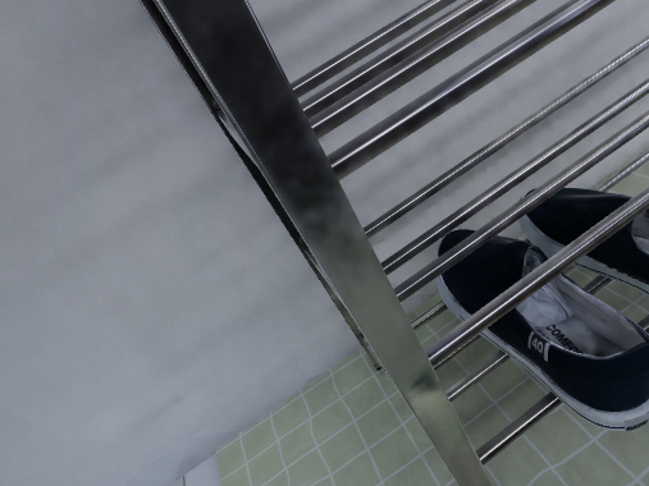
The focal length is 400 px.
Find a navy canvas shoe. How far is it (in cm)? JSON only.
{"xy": [556, 329], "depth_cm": 35.6}
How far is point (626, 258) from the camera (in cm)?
34.6
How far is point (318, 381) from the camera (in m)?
0.54
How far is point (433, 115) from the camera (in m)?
0.17
